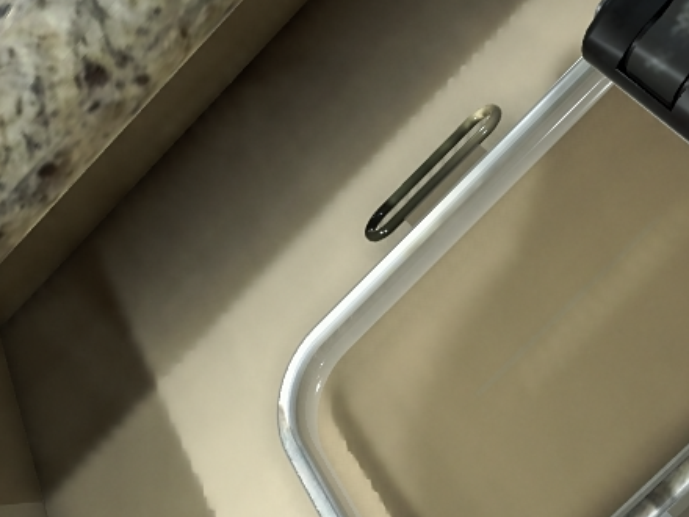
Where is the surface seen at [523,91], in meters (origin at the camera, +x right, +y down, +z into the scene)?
(0.064, -0.060, 0.281)

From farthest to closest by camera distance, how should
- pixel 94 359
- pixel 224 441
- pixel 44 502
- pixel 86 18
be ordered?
pixel 94 359 → pixel 44 502 → pixel 224 441 → pixel 86 18

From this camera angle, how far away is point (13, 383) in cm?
38.5

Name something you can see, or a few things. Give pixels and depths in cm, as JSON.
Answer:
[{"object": "lunch box lid", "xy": [570, 412], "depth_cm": 21.0}]

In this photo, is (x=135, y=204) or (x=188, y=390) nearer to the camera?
(x=188, y=390)

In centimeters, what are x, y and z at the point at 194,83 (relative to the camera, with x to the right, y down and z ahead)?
(-7.0, -8.2, 38.1)

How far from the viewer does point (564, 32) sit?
282mm

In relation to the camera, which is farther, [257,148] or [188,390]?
[257,148]

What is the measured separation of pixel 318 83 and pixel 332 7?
0.145ft

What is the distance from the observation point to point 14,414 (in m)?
0.37

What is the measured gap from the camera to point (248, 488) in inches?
10.91

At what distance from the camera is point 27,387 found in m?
0.38

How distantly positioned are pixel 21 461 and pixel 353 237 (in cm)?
17.2

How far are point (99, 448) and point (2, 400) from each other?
0.221 feet

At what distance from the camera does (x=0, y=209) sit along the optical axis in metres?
0.21

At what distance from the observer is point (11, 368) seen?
15.39 inches

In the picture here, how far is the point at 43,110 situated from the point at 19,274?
21.8 cm

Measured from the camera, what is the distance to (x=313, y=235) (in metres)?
0.31
